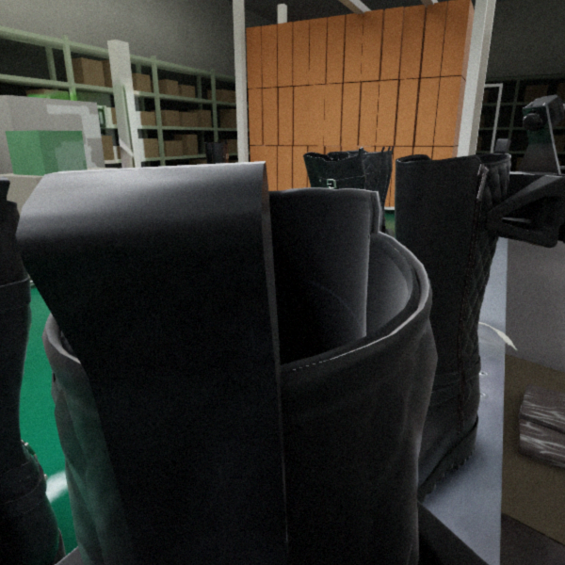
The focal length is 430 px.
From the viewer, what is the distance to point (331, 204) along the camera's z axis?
5.87 inches

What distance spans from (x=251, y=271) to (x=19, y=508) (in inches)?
15.67

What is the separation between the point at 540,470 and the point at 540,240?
1.443 meters

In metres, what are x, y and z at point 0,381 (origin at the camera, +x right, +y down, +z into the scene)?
(-0.188, 0.066, 0.287)

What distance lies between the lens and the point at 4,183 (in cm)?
25.7

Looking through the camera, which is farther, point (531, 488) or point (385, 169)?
point (531, 488)

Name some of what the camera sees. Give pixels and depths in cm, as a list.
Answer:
- black boot [235, 451]: 2.7 cm

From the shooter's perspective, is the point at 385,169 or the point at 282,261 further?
the point at 385,169

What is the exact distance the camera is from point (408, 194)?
1.173 ft

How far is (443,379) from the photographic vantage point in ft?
1.399

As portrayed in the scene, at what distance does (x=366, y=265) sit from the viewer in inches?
4.57

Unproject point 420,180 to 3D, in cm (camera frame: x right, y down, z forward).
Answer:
(11.3, -8.3, 35.1)

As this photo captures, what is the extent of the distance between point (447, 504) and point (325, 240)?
0.387 metres

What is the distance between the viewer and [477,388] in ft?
1.559

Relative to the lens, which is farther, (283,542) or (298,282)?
(298,282)

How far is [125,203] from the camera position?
0.019m

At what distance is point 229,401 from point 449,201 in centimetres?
37.5

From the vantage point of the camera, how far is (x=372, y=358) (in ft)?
0.110
